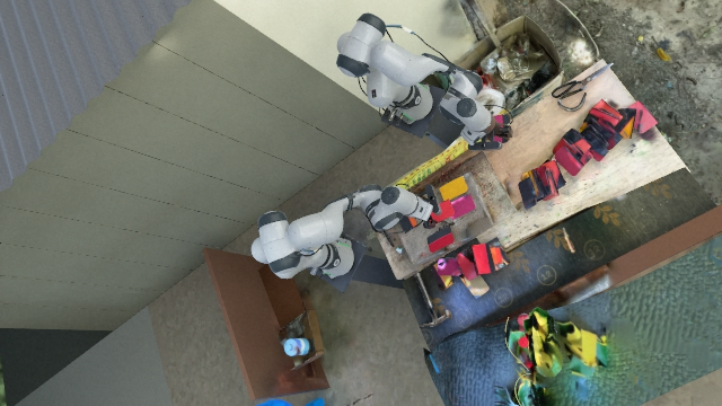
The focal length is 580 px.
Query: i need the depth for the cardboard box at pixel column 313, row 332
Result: Around 10.3 feet.
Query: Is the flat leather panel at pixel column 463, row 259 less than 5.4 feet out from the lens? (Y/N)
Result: N.
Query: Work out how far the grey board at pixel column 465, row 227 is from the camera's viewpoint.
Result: Around 7.6 feet.
